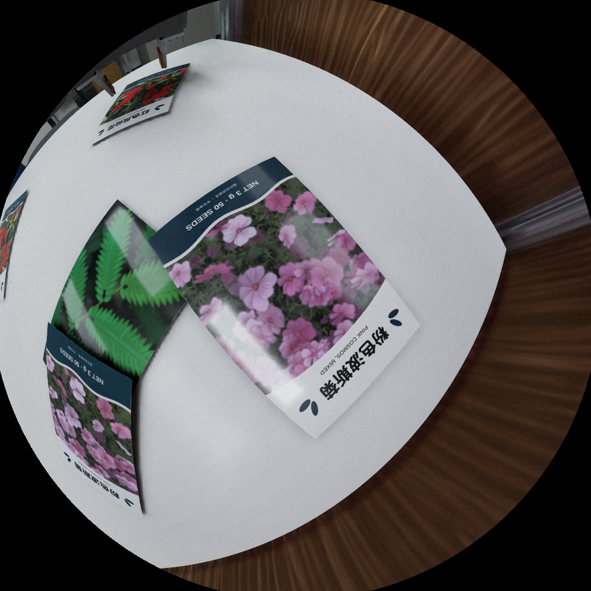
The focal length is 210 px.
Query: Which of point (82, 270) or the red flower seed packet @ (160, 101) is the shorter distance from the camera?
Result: point (82, 270)
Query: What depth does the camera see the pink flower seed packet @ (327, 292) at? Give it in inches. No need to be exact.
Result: 5
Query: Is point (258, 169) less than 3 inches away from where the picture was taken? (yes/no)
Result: No
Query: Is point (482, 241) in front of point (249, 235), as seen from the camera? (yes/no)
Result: No
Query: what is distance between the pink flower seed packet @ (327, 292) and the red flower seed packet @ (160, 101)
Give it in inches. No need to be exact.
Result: 11
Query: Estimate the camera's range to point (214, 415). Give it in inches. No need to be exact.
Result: 5
